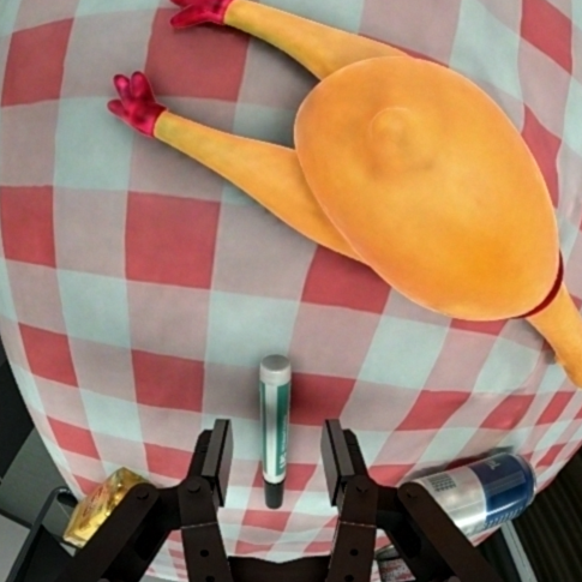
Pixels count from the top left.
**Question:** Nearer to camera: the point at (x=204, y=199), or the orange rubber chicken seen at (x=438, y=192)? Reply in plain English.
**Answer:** The orange rubber chicken seen at (x=438, y=192) is closer to the camera.

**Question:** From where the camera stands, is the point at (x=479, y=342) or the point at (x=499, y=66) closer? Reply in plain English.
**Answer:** The closer one is the point at (x=499, y=66).

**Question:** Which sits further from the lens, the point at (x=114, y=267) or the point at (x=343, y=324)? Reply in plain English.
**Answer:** The point at (x=343, y=324) is farther.

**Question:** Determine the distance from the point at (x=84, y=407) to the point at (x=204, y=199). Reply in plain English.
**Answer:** 15.8 centimetres

